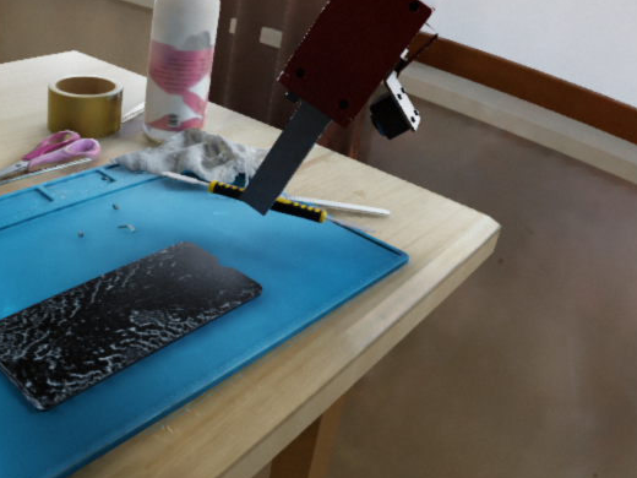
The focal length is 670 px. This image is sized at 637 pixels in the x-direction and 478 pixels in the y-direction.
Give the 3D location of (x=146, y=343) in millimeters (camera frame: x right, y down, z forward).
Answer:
(-91, 54, 339)

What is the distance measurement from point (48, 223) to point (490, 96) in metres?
0.51

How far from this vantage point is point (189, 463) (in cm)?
28.4

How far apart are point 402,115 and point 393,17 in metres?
0.10

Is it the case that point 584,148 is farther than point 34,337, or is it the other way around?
point 584,148

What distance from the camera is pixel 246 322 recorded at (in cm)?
37.6

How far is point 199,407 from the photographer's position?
31.4 centimetres

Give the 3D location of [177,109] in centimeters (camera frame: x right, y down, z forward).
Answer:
(-12.5, -11.3, 57.0)

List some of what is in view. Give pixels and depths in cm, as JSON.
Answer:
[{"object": "pink handled scissors", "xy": [50, 153], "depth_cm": 51.3}, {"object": "black phone", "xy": [183, 275], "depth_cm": 39.9}]

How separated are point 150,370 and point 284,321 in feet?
0.29

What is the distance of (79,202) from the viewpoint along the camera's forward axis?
1.513ft

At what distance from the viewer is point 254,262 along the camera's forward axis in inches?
17.09

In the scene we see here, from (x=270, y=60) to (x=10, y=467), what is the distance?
69.0cm

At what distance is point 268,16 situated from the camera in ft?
2.73

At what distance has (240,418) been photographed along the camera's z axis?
1.029ft

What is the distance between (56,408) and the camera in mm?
290
